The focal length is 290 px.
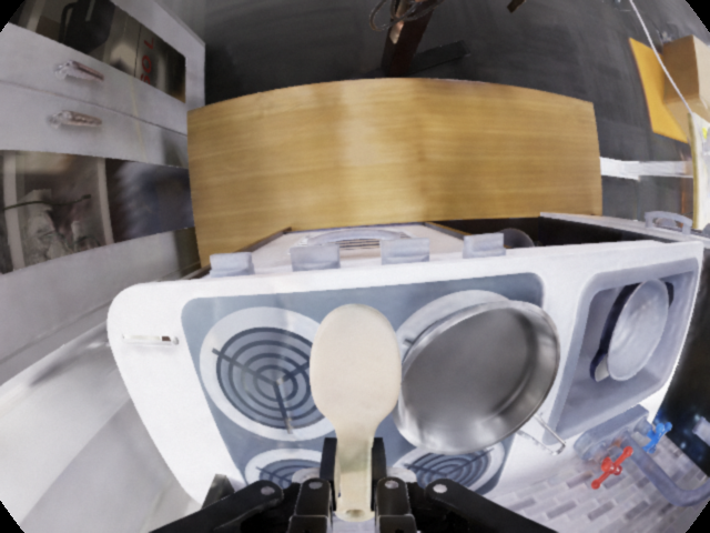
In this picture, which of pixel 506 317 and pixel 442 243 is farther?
pixel 442 243

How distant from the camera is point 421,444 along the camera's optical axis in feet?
0.570

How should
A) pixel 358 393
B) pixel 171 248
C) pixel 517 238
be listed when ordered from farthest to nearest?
pixel 171 248 > pixel 517 238 > pixel 358 393

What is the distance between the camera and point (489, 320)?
179 mm

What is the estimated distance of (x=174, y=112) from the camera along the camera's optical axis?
705 millimetres

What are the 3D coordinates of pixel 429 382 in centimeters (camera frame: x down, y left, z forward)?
(8.1, -5.2, 18.9)

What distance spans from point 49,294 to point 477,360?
60.6 cm

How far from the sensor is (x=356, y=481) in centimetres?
13.1

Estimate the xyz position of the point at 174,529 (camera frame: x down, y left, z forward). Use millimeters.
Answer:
(84, 58, 54)

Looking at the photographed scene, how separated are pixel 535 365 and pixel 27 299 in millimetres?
650

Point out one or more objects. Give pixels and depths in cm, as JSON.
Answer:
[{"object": "toy kitchen cabinet door", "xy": [661, 224], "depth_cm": 31.9}, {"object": "faucet", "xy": [627, 440], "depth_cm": 18.5}, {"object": "red tap handle", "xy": [596, 484], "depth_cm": 16.9}, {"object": "wooden utensil", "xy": [342, 360], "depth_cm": 11.5}, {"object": "steel pan", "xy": [489, 353], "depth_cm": 18.5}]

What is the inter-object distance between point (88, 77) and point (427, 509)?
0.760 metres

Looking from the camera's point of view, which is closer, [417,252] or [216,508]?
[216,508]

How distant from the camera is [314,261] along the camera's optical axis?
0.737ft

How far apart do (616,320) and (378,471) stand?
0.267 metres

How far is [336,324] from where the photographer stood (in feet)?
0.369

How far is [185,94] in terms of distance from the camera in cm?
75.9

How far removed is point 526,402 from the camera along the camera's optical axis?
181 millimetres
